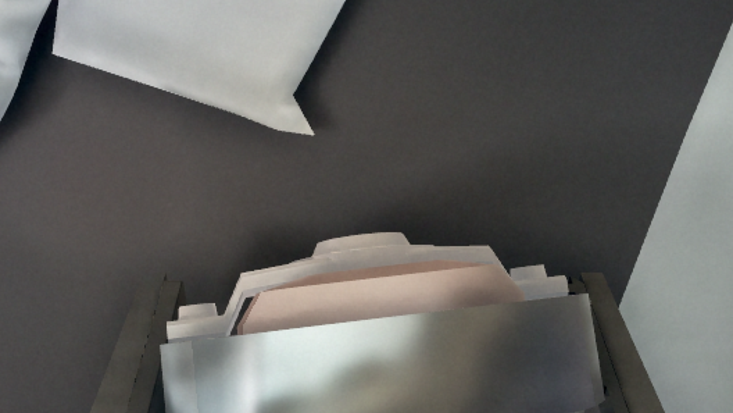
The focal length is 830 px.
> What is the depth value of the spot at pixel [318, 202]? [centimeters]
I'd say 15.4 centimeters.
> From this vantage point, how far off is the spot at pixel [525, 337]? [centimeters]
It's 10.0 centimeters away.
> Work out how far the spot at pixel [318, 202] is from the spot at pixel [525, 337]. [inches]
Close to 2.5 inches.
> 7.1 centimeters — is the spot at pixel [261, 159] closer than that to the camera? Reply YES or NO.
NO
